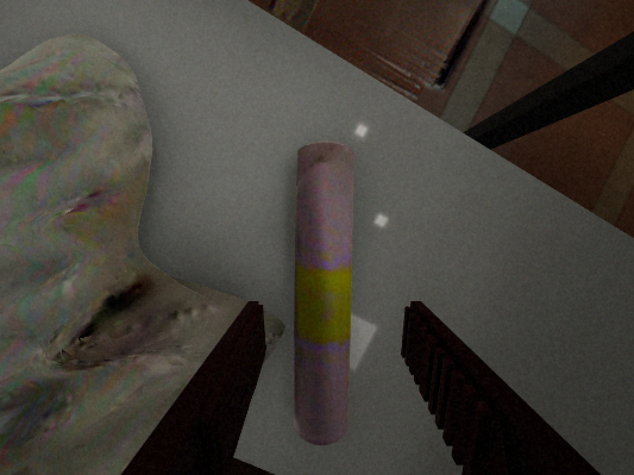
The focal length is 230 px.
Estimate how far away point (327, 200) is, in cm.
11.1
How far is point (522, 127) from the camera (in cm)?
34.8
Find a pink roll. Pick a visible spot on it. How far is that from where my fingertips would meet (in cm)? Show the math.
Where the fingertips would meet: at (334, 330), depth ~ 8.7 cm
Pink roll: at (315, 370), depth ~ 11.4 cm
Forward = object depth - fingertip depth = 11.4 - 8.7 = 2.7 cm
Right of the fingertips ~ -0.7 cm
Down from the fingertips ~ 3.1 cm
Total distance = sqrt(forward**2 + right**2 + down**2) = sqrt(2.7**2 + (-0.7)**2 + 3.1**2) = 4.2 cm
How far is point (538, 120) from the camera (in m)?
0.325
